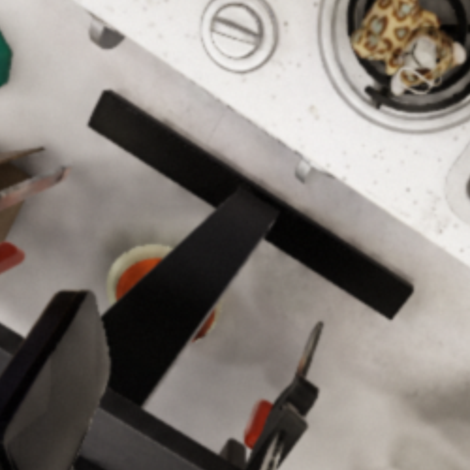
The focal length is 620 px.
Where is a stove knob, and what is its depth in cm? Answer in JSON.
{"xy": [234, 31], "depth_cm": 39.7}
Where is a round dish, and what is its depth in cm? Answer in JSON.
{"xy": [117, 267], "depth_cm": 107.9}
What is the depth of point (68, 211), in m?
1.111
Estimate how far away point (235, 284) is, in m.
1.116
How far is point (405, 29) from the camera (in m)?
0.363
